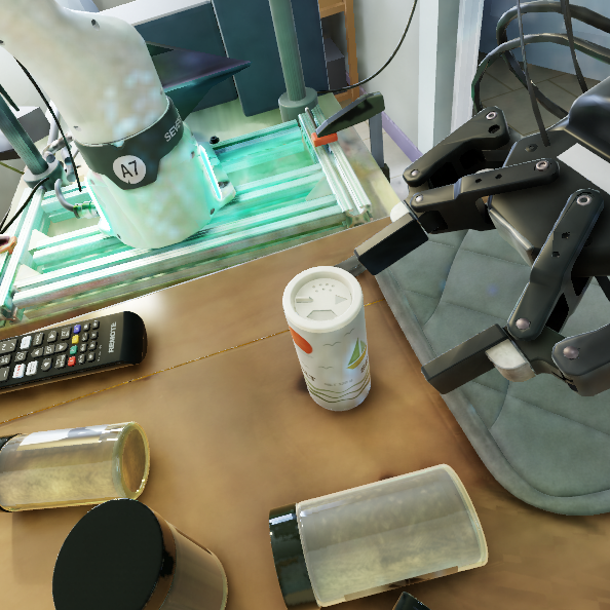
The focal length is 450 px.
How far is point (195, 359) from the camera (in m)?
0.330
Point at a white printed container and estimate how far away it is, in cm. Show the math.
Pixel: (344, 371)
Endpoints: (293, 342), (366, 335)
Apparent span = √((366 − 293)² + (342 − 335)²) = 73 px
True span ≈ 3.9 cm
Distance = focal length × true span / apparent span = 450 × 3.9 / 73 = 24.0 cm
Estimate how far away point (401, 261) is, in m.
0.338
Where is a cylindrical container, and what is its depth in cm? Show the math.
Pixel: (391, 556)
Endpoints: (305, 556), (475, 511)
Apparent span = √((475 − 305)² + (556 − 511)²) = 176 px
True span ≈ 7.7 cm
Distance = focal length × true span / apparent span = 450 × 7.7 / 176 = 19.7 cm
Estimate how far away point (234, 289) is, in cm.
36.9
